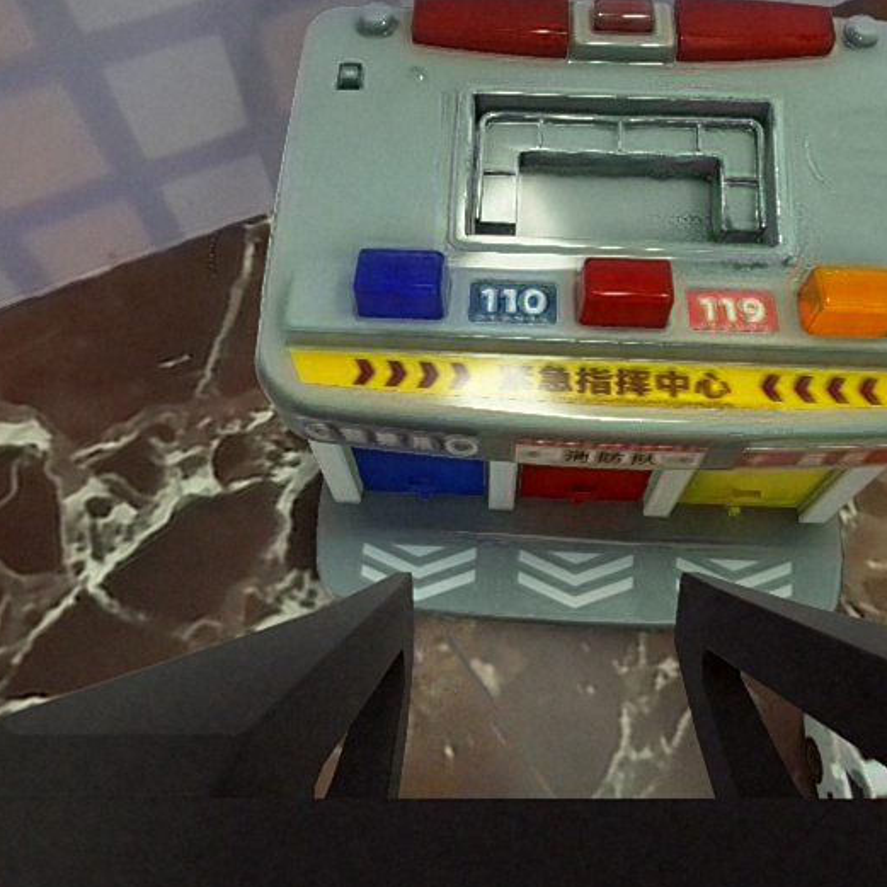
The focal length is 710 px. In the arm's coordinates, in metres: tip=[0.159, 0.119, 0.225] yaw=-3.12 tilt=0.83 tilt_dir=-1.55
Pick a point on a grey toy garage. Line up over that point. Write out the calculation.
Grey toy garage: pixel (668, 247)
Going straight down, the gripper lands at: (507, 736)
Offset right in the picture ≈ 0.051 m
Offset up in the picture ≈ 0.133 m
Picture right, in the arm's axes = (cos(yaw), sin(yaw)) = (cos(-3.12), sin(-3.12)) = (-1.000, -0.022)
Picture up, in the arm's axes = (-sin(yaw), cos(yaw)) = (0.022, -1.000)
Move = offset right × picture right + offset up × picture up = 0.051 × (-1.000, -0.022) + 0.133 × (0.022, -1.000) = (-0.048, -0.134) m
New position = tip + move = (0.159, 0.119) + (-0.048, -0.134) = (0.111, -0.015) m
Length of the move = √((-0.048)² + (-0.134)²) = 0.142 m
Lined up already (within 0.02 m)? 0.142 ≥ 0.02, so no
